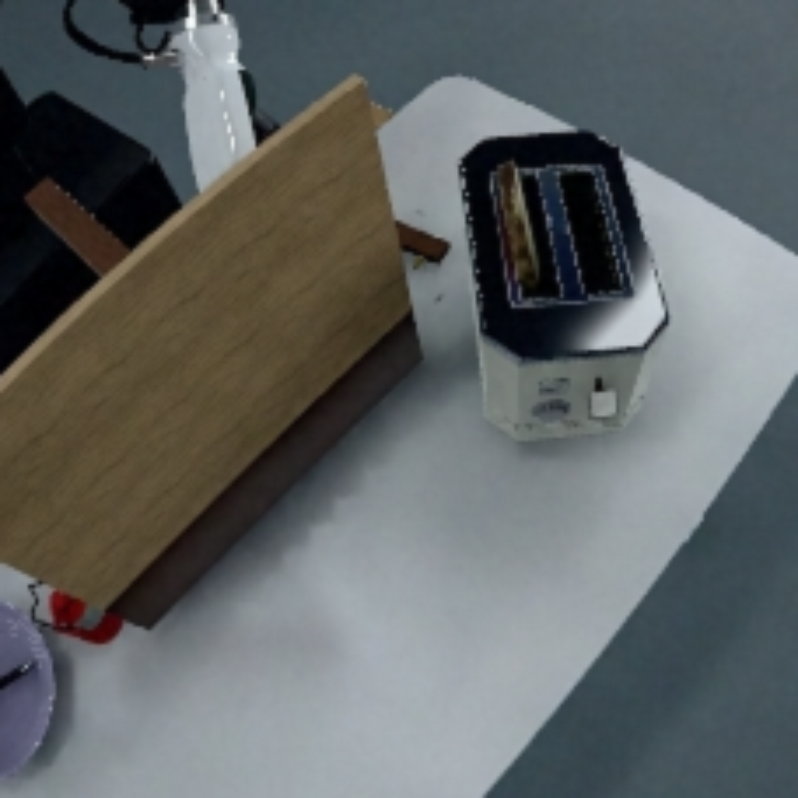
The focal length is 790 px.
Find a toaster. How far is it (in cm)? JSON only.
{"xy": [593, 309], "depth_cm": 60.9}
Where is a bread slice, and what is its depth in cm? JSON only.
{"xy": [509, 194], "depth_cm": 61.0}
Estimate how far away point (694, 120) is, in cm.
182.3
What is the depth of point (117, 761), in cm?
69.7
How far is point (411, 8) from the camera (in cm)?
210.9
